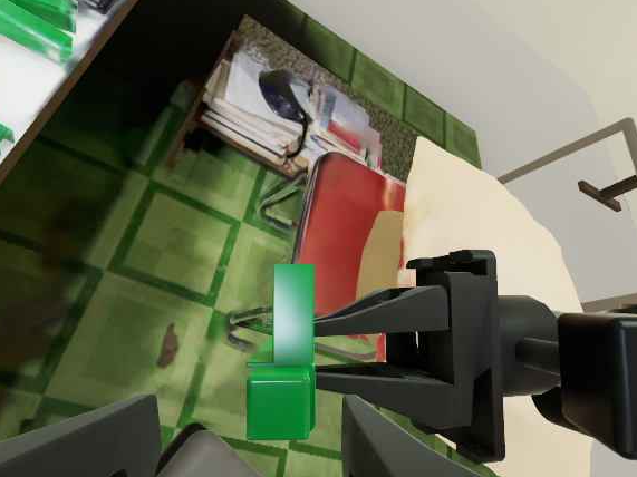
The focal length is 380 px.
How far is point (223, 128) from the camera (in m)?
0.931
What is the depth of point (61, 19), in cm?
32.7
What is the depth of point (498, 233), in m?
0.455
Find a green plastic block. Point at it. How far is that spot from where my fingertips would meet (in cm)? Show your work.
Where the fingertips would meet: at (250, 421), depth ≈ 8.1 cm
Green plastic block: at (288, 396), depth ≈ 9.4 cm
Ahead = object depth - fingertip depth = 9.4 - 8.1 = 1.3 cm
Right of the fingertips ≈ 0.7 cm
Down from the fingertips ≈ -0.1 cm
Distance = √(ahead² + right² + down²) = √(1.3² + 0.7² + (-0.1)²) = 1.5 cm
